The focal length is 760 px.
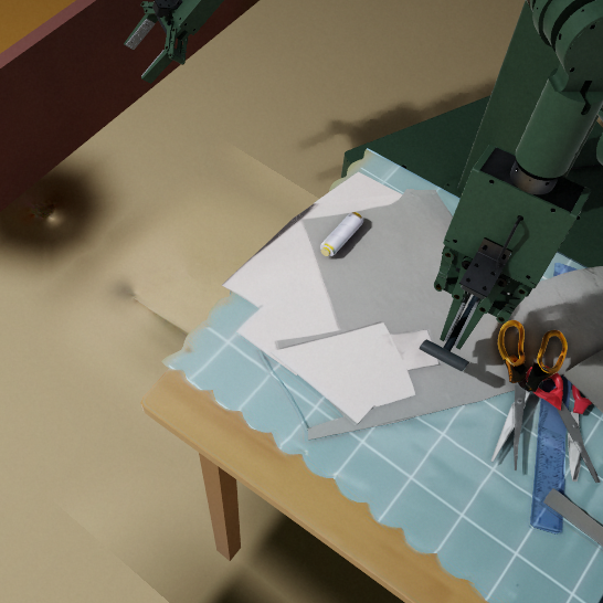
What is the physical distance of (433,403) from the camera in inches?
32.39

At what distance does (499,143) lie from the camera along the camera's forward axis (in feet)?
4.697

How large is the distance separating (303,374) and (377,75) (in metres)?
1.627

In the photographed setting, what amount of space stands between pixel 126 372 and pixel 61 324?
209 mm

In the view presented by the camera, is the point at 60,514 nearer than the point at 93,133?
Yes

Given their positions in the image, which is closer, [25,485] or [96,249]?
[25,485]

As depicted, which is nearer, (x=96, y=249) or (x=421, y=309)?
(x=421, y=309)

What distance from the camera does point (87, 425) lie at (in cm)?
164.7

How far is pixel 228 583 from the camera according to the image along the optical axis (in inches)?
58.76

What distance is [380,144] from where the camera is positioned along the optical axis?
1.700 metres

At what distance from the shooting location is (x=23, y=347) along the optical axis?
5.698ft

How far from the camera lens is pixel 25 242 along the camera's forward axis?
6.196ft

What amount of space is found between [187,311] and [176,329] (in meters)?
0.054

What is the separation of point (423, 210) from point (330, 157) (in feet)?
3.816

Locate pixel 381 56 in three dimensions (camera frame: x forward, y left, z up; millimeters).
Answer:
(2301, -239, 734)

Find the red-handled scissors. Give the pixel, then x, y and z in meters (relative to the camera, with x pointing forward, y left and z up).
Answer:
(552,397), at (0.825, -0.271, -0.103)

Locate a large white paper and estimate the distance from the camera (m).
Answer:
[289, 254], 0.914 m

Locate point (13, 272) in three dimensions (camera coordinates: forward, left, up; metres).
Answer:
(1.841, 0.709, 0.072)

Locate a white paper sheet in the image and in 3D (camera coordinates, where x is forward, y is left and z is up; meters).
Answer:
[325,365], at (0.837, -0.026, -0.070)

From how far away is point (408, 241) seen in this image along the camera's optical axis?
36.74 inches

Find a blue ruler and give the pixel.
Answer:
(545, 467)
